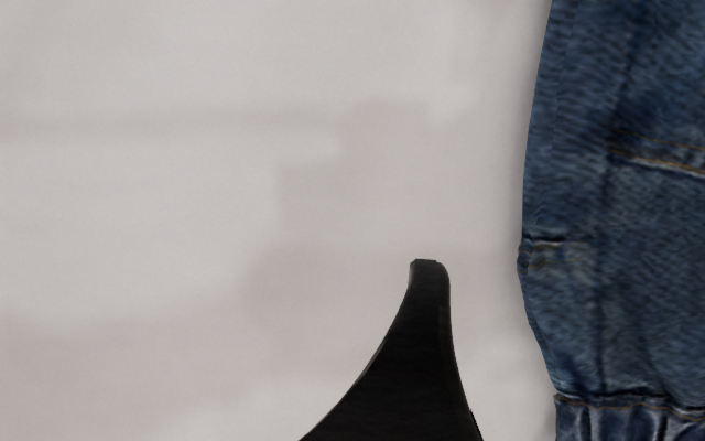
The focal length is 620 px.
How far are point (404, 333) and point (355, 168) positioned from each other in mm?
96

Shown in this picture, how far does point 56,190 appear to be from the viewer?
7.52 inches

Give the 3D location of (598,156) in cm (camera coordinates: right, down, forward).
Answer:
(6.3, -1.6, 15.9)

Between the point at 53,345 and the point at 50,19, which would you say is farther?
the point at 53,345

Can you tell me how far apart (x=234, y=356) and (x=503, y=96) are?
0.126 m

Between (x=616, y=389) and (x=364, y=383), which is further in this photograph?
(x=616, y=389)

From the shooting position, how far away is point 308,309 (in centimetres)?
20.6

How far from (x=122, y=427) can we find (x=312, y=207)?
12.3cm

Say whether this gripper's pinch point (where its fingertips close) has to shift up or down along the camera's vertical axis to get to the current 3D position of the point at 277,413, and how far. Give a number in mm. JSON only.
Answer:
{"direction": "down", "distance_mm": 55}

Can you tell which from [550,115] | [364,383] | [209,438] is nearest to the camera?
[364,383]

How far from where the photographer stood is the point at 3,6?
16.6 cm

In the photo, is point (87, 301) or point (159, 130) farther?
point (87, 301)

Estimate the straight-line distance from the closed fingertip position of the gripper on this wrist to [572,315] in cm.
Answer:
6.0

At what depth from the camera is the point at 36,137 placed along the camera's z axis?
183 mm

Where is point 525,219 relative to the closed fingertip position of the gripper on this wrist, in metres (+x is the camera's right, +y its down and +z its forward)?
(0.001, -0.017, 0.048)

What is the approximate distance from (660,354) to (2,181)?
205mm

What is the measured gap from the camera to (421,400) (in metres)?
0.074

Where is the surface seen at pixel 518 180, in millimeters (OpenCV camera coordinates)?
(48, -12, 180)

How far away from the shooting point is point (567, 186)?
16.4 centimetres

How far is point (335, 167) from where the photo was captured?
182 millimetres

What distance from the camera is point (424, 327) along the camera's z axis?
92 millimetres

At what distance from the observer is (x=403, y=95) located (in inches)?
6.70

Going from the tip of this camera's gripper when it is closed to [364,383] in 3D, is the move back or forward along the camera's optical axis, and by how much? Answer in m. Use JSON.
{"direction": "back", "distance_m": 0.046}

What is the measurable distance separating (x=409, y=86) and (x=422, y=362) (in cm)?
10.2

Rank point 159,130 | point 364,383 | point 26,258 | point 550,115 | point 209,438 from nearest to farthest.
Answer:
point 364,383
point 550,115
point 159,130
point 26,258
point 209,438

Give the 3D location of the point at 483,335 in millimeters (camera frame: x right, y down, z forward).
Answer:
(43, 38, 207)
